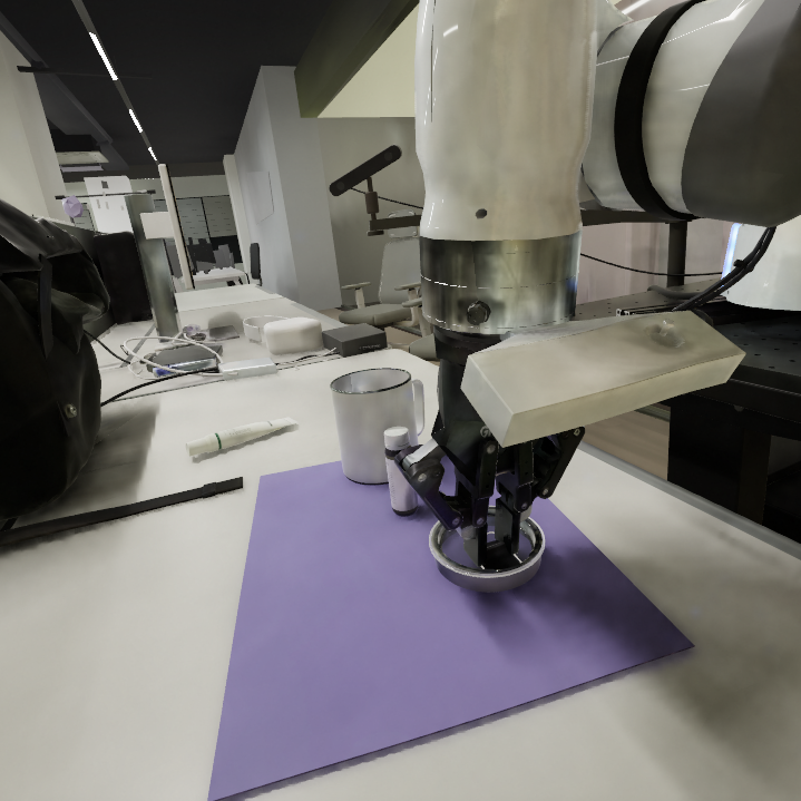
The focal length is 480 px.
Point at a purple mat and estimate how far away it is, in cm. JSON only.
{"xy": [335, 677], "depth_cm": 27.1}
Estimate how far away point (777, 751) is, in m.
0.216
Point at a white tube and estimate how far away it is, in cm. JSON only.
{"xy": [230, 437], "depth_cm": 61.1}
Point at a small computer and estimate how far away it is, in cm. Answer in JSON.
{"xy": [351, 336], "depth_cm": 106.7}
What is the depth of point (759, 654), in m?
0.262
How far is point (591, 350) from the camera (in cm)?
21.4
